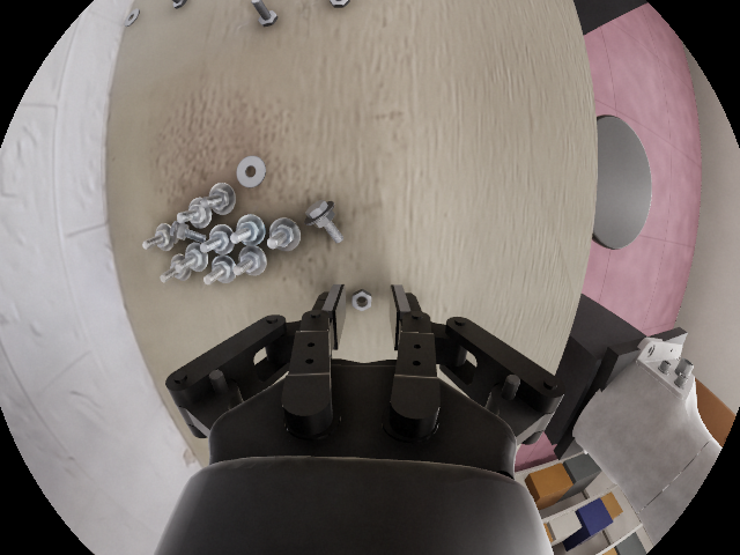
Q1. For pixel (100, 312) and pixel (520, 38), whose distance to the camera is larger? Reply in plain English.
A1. Pixel (100, 312) is further away.

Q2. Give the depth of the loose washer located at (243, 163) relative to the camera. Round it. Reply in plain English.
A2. 14 centimeters from the camera.

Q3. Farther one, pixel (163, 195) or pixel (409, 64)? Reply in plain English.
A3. Pixel (163, 195) sits farther back.

